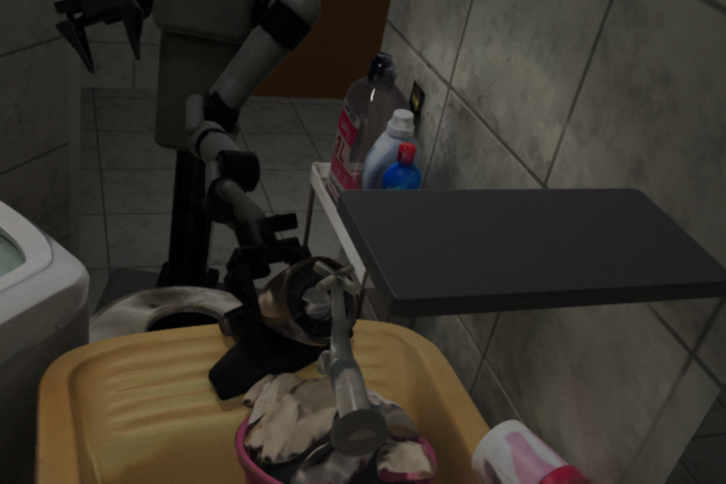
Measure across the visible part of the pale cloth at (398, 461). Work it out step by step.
Real size ≈ 7.0 cm
Edge pixels: (376, 461), (432, 461)
Size in the image = 432 - 376 = 56 px
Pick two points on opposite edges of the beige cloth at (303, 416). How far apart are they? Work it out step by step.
Real size ≈ 12.2 cm
Edge pixels: (249, 420), (337, 415)
Size in the image = √((337 - 249)² + (420 - 415)²) = 88 px
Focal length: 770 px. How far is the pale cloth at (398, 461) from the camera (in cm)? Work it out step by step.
Depth = focal length × real size / size in the image = 770 × 7.0 / 56 = 96.2 cm
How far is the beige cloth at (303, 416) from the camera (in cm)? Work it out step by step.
Depth = focal length × real size / size in the image = 770 × 12.2 / 88 = 106.8 cm
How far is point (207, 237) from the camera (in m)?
1.99
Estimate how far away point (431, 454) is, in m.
1.03
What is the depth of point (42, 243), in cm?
115.1
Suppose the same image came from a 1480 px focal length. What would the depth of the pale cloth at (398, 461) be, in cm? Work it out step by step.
Depth = focal length × real size / size in the image = 1480 × 7.0 / 56 = 185.0 cm
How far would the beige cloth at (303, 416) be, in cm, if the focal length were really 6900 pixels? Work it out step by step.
Depth = focal length × real size / size in the image = 6900 × 12.2 / 88 = 956.6 cm
